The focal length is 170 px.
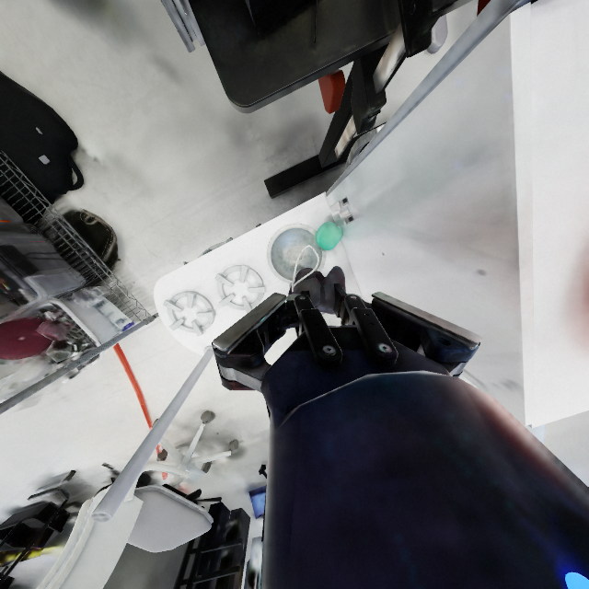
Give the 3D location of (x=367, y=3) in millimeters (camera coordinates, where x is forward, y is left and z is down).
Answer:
(147, -63, -249)

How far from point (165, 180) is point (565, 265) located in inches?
44.57

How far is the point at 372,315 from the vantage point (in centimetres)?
10.1

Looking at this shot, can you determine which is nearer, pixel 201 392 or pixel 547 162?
pixel 547 162

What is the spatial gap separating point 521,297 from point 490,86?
124mm

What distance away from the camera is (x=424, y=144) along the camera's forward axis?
134mm

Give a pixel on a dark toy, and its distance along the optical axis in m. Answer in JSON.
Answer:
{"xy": [303, 279], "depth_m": 0.144}

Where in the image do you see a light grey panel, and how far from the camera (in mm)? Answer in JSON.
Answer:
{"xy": [444, 67], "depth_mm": 103}

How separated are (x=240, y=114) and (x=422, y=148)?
0.919 meters

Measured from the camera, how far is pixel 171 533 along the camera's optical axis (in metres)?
0.915

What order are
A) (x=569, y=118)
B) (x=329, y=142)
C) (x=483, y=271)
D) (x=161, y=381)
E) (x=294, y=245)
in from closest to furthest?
(x=569, y=118), (x=483, y=271), (x=294, y=245), (x=329, y=142), (x=161, y=381)

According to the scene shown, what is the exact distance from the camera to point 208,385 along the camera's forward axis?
1166 mm

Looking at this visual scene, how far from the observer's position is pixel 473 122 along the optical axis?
100 millimetres

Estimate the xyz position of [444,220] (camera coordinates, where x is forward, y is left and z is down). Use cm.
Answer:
(14.6, -12.7, -6.3)

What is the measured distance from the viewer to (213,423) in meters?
1.284

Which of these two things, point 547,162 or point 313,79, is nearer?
point 547,162

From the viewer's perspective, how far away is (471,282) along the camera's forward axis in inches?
5.80

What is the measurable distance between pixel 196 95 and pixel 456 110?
103.2 centimetres

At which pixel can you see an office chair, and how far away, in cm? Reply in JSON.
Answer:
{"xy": [155, 504], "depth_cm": 83.7}

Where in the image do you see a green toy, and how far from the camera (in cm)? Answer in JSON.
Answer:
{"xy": [324, 240], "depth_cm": 40.9}

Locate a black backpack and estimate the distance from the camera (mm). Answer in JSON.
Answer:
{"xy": [43, 127], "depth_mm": 648}

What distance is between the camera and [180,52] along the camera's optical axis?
0.653 meters
